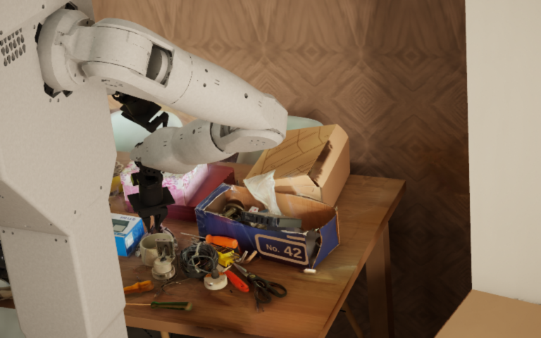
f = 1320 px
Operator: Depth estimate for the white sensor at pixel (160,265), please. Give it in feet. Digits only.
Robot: 10.7
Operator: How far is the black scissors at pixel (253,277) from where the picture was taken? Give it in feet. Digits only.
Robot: 10.6
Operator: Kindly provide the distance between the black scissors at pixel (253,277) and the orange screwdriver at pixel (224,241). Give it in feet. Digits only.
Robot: 0.5
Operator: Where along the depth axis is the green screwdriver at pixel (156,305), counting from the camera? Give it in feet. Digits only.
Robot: 10.4
